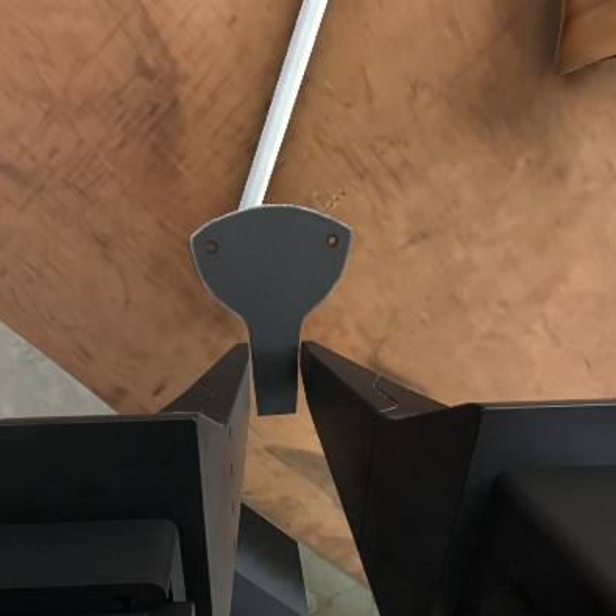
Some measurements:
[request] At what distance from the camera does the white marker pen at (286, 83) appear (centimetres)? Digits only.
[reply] 11.8
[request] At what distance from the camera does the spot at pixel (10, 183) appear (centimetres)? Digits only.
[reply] 11.0
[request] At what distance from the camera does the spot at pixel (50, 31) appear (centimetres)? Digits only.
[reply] 9.9
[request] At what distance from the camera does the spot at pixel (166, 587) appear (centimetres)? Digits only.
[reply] 3.3
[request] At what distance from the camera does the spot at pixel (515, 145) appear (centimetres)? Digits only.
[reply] 15.6
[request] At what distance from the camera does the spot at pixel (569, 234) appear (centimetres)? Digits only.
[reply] 17.8
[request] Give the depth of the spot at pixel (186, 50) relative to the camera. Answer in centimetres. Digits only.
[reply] 11.2
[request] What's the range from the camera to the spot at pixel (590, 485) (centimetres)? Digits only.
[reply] 4.5
